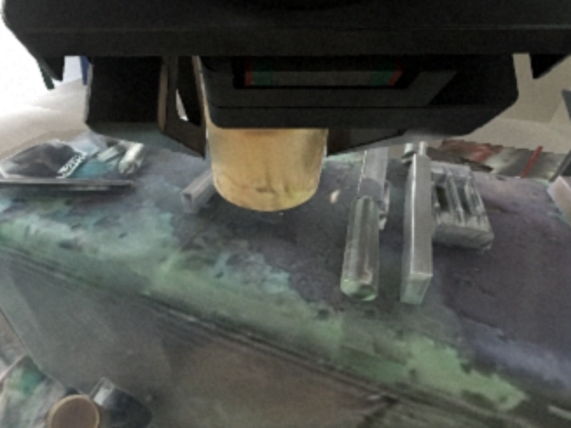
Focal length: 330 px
Query: Between the long thin metal bar at (x=35, y=184) and the long grey metal bar at (x=362, y=236), how far is it?
Result: 192 mm
Query: Which one is closer to the lens, the long thin metal bar at (x=35, y=184) or the long grey metal bar at (x=362, y=236), in this image?
Result: the long grey metal bar
Query: What's the camera's distance to the surface at (x=266, y=109)?
Result: 75 mm
Query: How much distance separates the camera from the slotted tool holder at (x=468, y=231)?
Result: 163 mm
Query: How far away from the viewer does the surface at (x=418, y=214) sit?
Result: 166 mm
